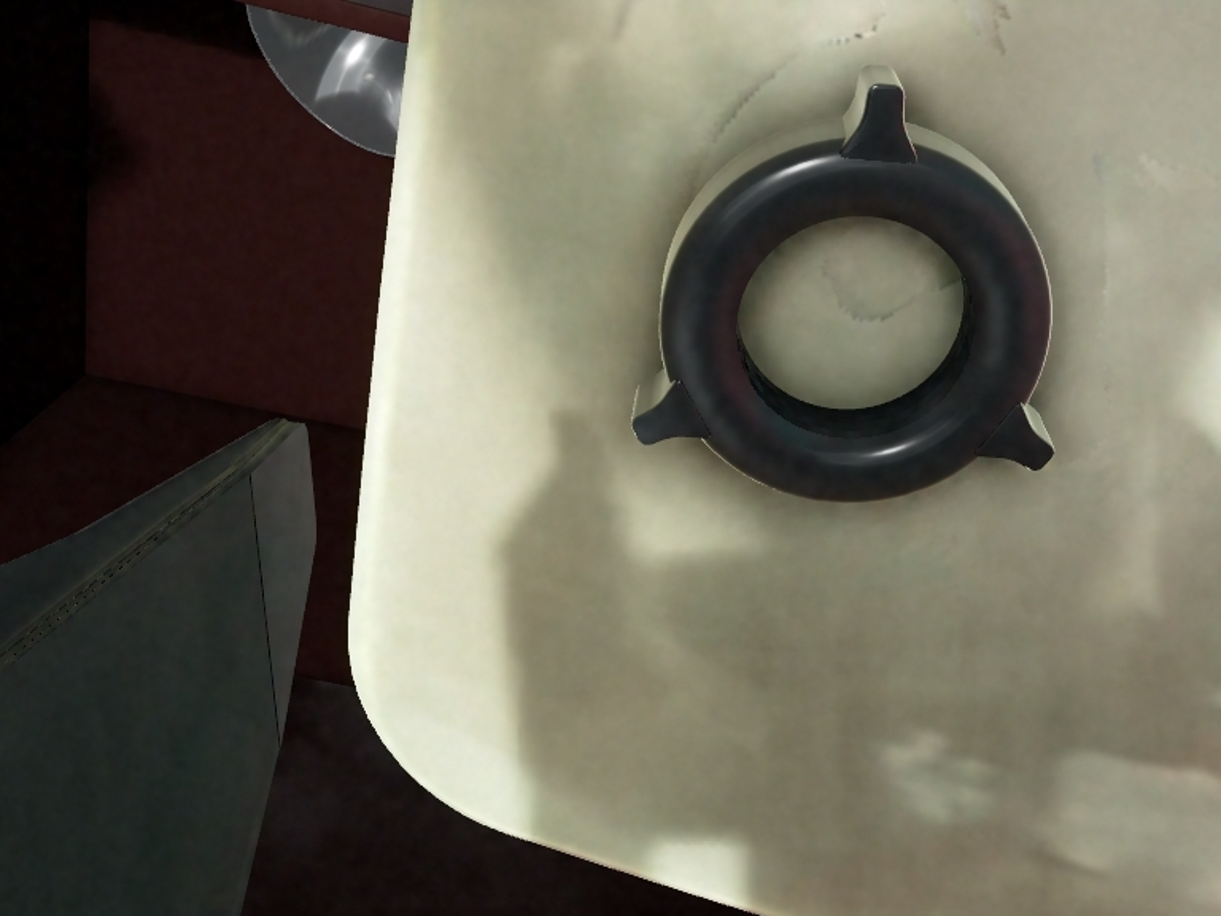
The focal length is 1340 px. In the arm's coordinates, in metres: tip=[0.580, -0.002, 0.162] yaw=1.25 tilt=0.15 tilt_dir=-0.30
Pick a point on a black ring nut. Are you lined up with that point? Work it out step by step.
Black ring nut: pixel (1007, 301)
Spot straight below the gripper: (773, 279)
Offset right in the image: about 0.031 m
Offset up in the image: about 0.002 m
Image right, in the arm's axes = (cos(yaw), sin(yaw)) = (cos(1.25), sin(1.25)) = (0.315, 0.949)
Image up, in the arm's axes = (-sin(yaw), cos(yaw)) = (-0.949, 0.315)
Move = offset right * image right + offset up * image up = 0.031 * (0.315, 0.949) + 0.002 * (-0.949, 0.315) = (0.008, 0.030) m
Goal = tip + move = (0.580, -0.002) + (0.008, 0.030) = (0.588, 0.028) m
Distance to move = sqrt(0.008^2 + 0.030^2) = 0.031 m
Lined up (within 0.02 m)? 0.031 >= 0.02, so no
